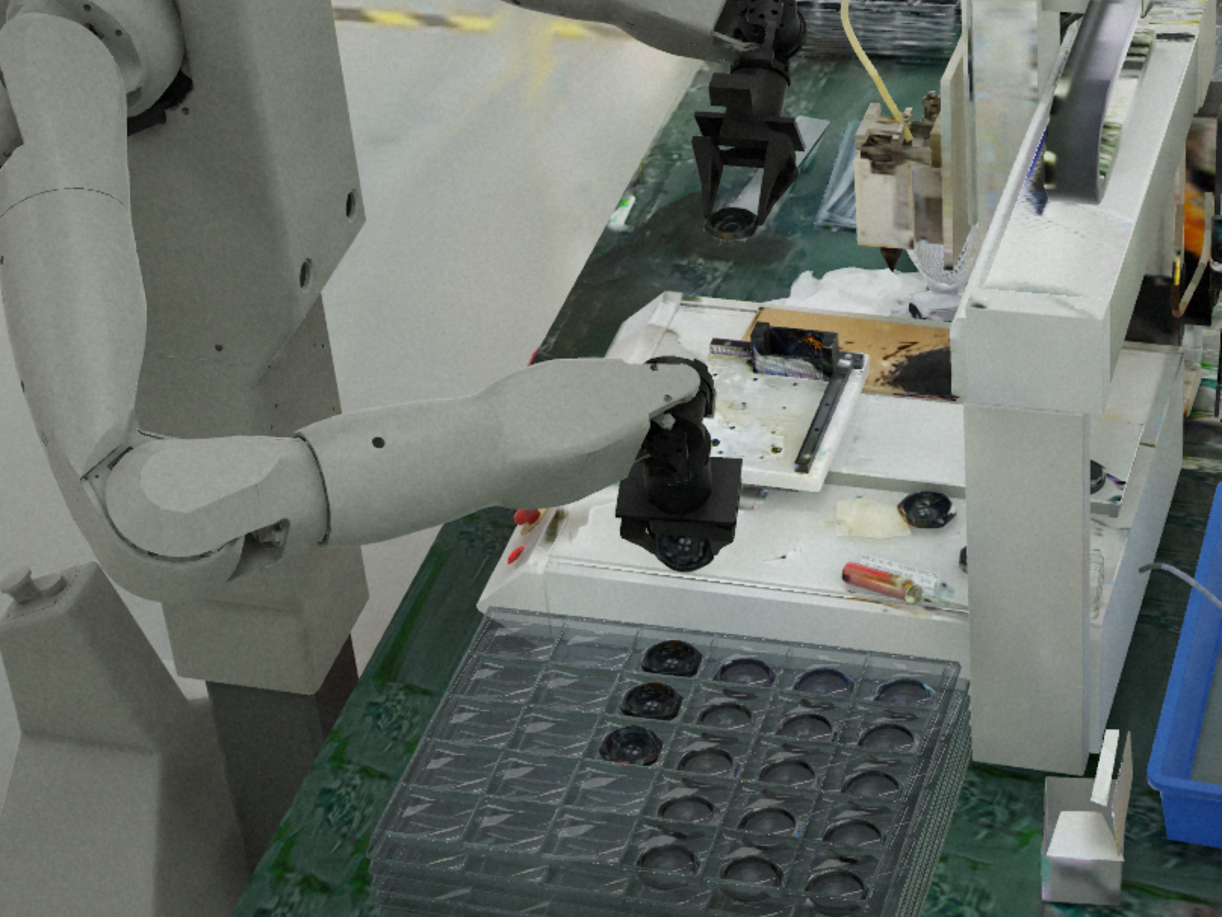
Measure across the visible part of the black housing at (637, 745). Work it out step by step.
Real size ≈ 5.2 cm
Edge pixels: (603, 741), (662, 748)
Apparent size = √((662 − 603)² + (748 − 741)²) = 59 px
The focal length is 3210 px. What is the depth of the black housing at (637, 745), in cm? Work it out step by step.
Depth = focal length × real size ÷ apparent size = 3210 × 5.2 ÷ 59 = 282.9 cm
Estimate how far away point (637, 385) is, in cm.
258.9
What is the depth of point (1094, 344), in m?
2.534
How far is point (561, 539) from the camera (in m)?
2.942
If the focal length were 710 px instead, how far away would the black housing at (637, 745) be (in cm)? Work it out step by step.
Depth = focal length × real size ÷ apparent size = 710 × 5.2 ÷ 59 = 62.6 cm
